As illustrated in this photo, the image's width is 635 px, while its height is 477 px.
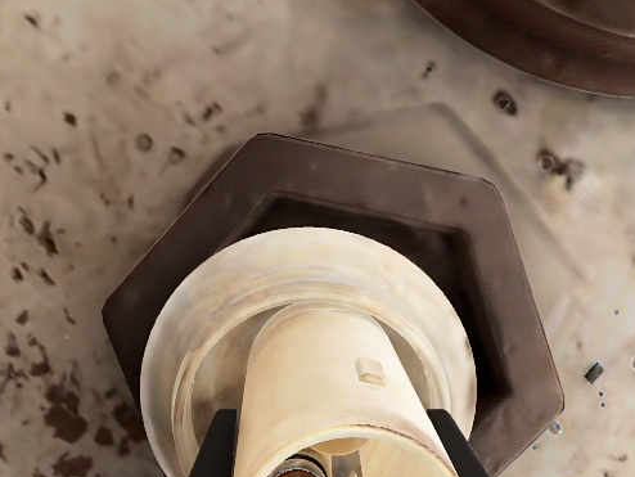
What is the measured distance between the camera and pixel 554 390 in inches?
7.32

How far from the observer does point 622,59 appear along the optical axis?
20.5cm

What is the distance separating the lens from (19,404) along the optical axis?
22.1cm

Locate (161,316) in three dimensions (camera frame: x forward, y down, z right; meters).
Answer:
(0.157, 0.017, -0.033)

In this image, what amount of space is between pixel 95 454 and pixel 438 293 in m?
0.127

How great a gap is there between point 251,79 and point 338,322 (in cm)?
9.8

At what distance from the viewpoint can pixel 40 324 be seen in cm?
21.8

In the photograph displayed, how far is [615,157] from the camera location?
218 mm

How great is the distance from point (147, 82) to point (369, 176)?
0.074 metres

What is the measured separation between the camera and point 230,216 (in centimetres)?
17.5

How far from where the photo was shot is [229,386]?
154 mm

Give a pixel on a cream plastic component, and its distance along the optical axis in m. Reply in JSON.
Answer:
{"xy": [325, 382], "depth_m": 0.105}

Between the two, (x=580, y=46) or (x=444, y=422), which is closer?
(x=444, y=422)

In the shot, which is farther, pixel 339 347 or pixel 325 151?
pixel 325 151

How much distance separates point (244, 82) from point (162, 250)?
0.060 metres

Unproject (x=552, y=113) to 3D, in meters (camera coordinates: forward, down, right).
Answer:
(0.215, -0.035, 0.066)

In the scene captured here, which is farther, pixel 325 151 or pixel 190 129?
pixel 190 129

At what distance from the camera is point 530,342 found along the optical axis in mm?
184
